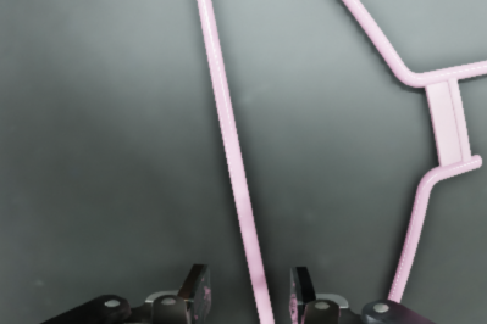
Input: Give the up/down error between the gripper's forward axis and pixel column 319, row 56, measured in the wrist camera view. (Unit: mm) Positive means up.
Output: 109
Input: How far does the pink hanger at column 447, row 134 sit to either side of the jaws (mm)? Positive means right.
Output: 99
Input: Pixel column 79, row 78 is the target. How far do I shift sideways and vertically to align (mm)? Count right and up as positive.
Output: (-94, 100)
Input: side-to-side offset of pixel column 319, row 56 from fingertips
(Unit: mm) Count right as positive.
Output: 33
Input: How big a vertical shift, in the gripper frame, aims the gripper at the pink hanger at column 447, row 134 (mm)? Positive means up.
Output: 70
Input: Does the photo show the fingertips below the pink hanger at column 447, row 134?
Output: yes
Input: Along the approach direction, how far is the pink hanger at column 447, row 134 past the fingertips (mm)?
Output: 7
